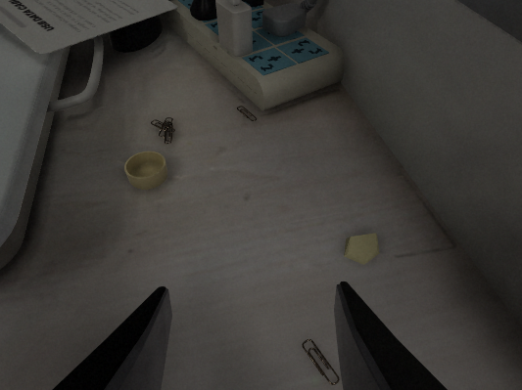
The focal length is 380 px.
- What offset, measured in the gripper's frame, separates the fingertips from the grey plug at pixel (276, 17)? I need it in millimetres. Answer in a sentence.
- I'd say 12 mm right, 56 mm up and 343 mm forward.
- What offset, measured in the gripper's frame, separates the fingertips from the white charger plug at pixel (237, 45)? I need it in millimetres. Answer in a sentence.
- I'd say 25 mm left, 34 mm up and 301 mm forward.
- What offset, measured in the gripper's frame, separates the fingertips from the spot at pixel (212, 346)? I need it in millimetres. Answer in a sentence.
- I'd say 28 mm left, 99 mm down and 74 mm forward.
